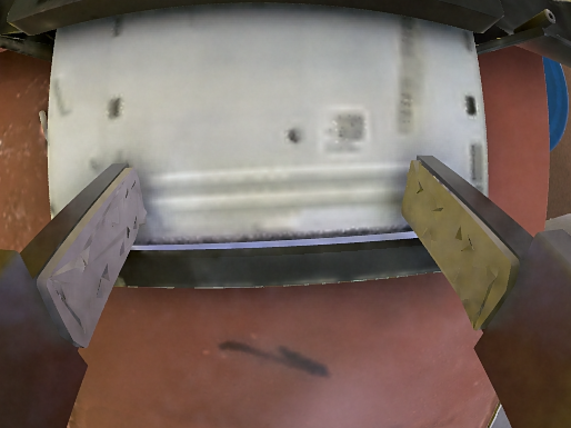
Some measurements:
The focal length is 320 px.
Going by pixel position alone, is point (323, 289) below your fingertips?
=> Yes.
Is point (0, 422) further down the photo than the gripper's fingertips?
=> Yes.
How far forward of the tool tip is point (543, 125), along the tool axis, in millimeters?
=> 34 millimeters in the pointing direction.
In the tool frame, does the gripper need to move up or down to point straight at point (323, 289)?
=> Go down.
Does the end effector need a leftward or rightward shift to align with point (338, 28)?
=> From what I can see, right.
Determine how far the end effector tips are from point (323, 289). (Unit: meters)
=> My estimate: 0.04 meters.
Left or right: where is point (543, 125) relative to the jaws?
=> Right, that's it.
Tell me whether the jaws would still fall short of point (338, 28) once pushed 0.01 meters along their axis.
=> Yes.
